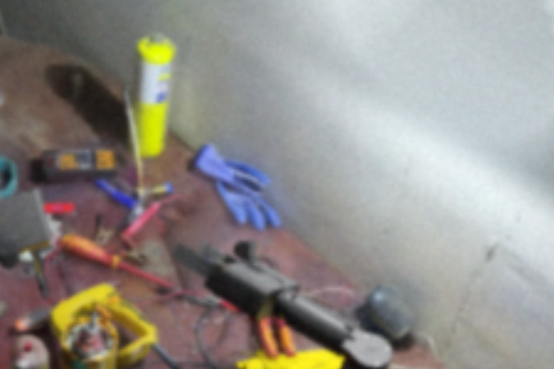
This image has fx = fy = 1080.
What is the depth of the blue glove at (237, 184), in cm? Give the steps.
Actual span ≈ 21.4 cm
Edges: (200, 147), (279, 226)
Span in pixels = √((279 - 200)² + (226 - 147)²) = 112 px
Distance from the camera = focal length · actual span / span in pixels = 1080 · 21.4 / 112 = 206.4 cm
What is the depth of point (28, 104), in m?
2.10
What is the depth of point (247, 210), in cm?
196.4
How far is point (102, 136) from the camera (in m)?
2.07
